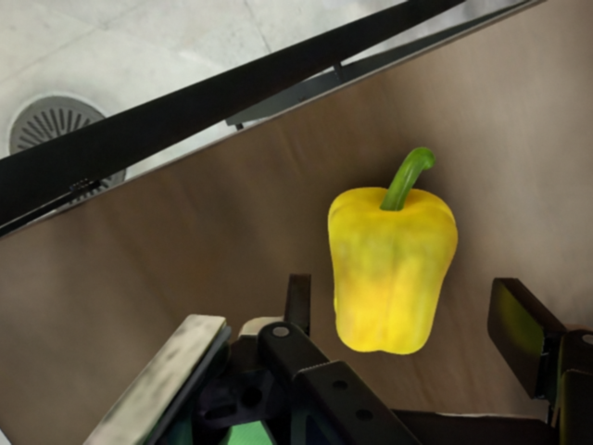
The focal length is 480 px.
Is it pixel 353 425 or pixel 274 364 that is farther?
pixel 274 364

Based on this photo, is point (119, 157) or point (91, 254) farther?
point (119, 157)

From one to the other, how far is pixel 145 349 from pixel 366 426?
0.163 m

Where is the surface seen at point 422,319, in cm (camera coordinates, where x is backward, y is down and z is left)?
(-16.8, 3.4, -4.4)

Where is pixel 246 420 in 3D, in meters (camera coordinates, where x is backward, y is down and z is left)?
(-0.119, 0.049, 0.012)

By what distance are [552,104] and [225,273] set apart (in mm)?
145

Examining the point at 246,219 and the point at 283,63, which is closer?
the point at 246,219

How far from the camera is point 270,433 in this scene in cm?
11.9

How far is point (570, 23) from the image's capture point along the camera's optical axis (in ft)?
0.558

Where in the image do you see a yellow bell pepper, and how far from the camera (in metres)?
[381,238], 0.155 metres

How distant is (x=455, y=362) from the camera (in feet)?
0.712

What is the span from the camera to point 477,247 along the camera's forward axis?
19.9cm

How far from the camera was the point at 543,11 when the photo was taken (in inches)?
6.66

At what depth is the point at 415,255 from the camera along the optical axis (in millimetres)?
153

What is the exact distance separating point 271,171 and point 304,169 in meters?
0.013

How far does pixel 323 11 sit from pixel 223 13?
6.85 inches

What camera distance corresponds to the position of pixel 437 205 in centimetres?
16.9

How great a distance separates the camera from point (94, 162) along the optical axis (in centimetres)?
26.7
